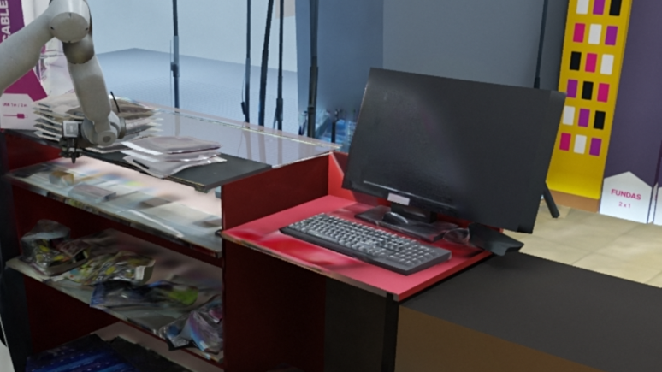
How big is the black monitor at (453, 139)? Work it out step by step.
Actual size ≈ 42.2 cm
Endpoints: (430, 241), (467, 80)
Size in the image = √((467 − 430)² + (241 − 80)²) = 165 px
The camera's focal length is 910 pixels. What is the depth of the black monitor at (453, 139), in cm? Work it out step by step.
Distance = focal length × actual size / size in the image = 910 × 42.2 / 165 = 232.7 cm
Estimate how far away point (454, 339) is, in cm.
204.8
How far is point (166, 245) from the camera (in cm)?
352.6
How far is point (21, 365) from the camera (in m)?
3.593
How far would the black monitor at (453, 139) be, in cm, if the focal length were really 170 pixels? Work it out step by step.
Distance = focal length × actual size / size in the image = 170 × 42.2 / 165 = 43.5 cm
